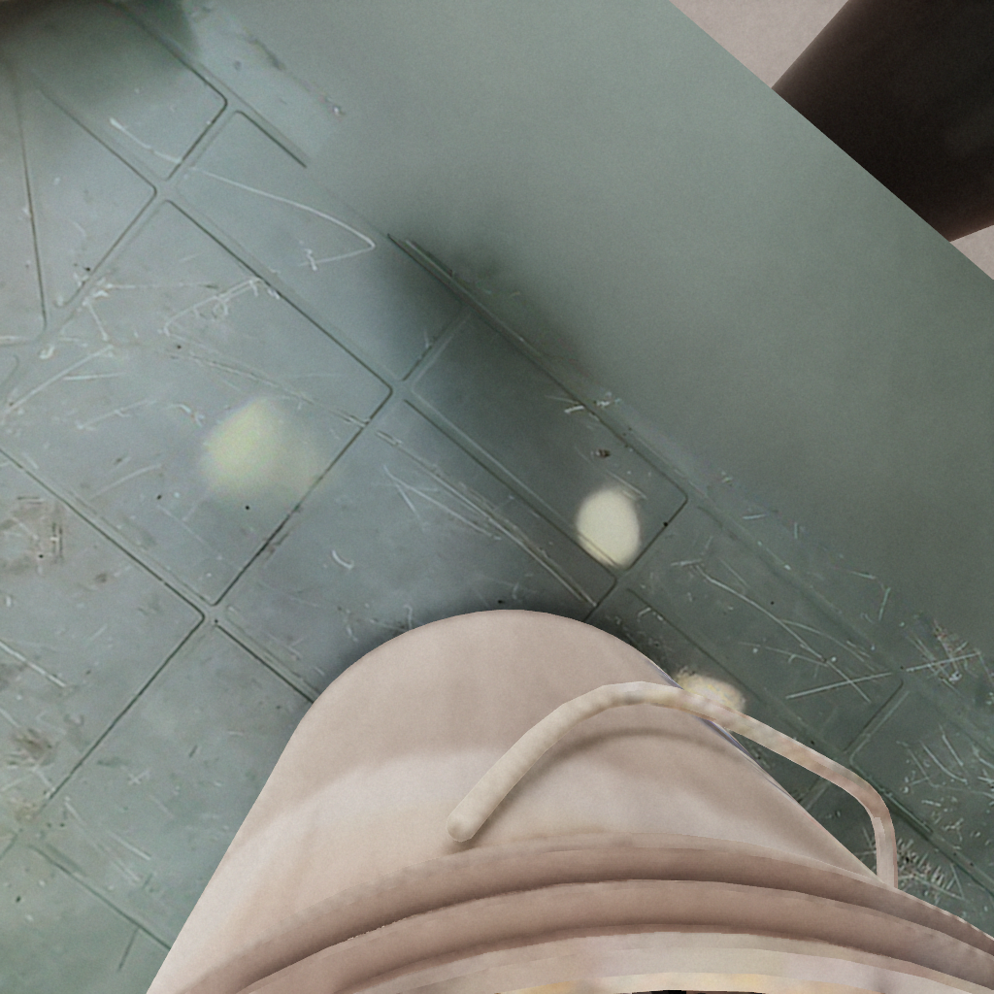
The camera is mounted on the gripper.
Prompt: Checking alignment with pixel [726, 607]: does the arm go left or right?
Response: Compared with the jaws, pixel [726, 607] is off to the right.

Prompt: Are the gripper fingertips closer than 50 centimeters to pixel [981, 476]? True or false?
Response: True.

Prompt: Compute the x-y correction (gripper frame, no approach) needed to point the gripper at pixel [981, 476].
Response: The sideways and vertical offset from the gripper's axis to pixel [981, 476] is 7.1 inches right and 2.7 inches up.

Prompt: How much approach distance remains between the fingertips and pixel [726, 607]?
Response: Along where the gripper points, the separation between its tips and pixel [726, 607] is 6.3 inches.

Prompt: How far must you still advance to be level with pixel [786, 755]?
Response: Along the tool axis, pixel [786, 755] sits beyond the tool tip by 1.2 inches.

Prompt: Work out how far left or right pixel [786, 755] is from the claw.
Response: Seen from the wrist camera, pixel [786, 755] is offset from the fingertips by 2.4 inches right.

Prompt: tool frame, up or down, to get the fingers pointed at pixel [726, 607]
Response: In the end effector's frame, pointing straight at pixel [726, 607] requires the gripper to move up.

